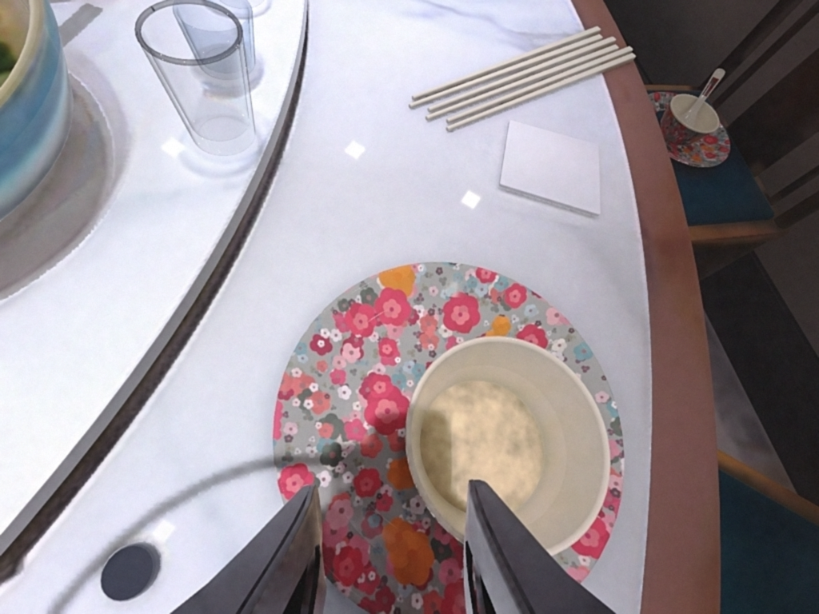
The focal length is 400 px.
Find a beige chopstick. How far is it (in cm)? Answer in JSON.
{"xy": [589, 33], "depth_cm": 45.5}
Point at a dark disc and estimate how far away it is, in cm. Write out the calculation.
Position in the image: (133, 564)
Edge pixels: (112, 554), (147, 589)
Span in pixels = √((147 − 112)² + (589 − 554)²) = 49 px
True span ≈ 2.5 cm
Depth = focal length × true span / span in pixels = 400 × 2.5 / 49 = 20.4 cm
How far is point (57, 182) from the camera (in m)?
0.249
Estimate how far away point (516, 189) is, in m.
0.347
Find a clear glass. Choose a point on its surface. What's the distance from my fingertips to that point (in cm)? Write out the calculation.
Where the fingertips would meet: pixel (390, 508), depth ≈ 9.2 cm
Clear glass: pixel (176, 39), depth ≈ 23.9 cm
Ahead = object depth − fingertip depth = 23.9 − 9.2 = 14.7 cm
Right of the fingertips ≈ -13.5 cm
Down from the fingertips ≈ -20.6 cm
Total distance = √(ahead² + right² + down²) = √(14.7² + (-13.5)² + (-20.6)²) = 28.7 cm
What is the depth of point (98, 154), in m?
0.262
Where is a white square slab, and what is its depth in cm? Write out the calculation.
Position in the image: (533, 157)
Edge pixels: (504, 154), (599, 181)
Span in pixels = √((599 − 504)² + (181 − 154)²) = 99 px
True span ≈ 9.2 cm
Depth = focal length × true span / span in pixels = 400 × 9.2 / 99 = 37.2 cm
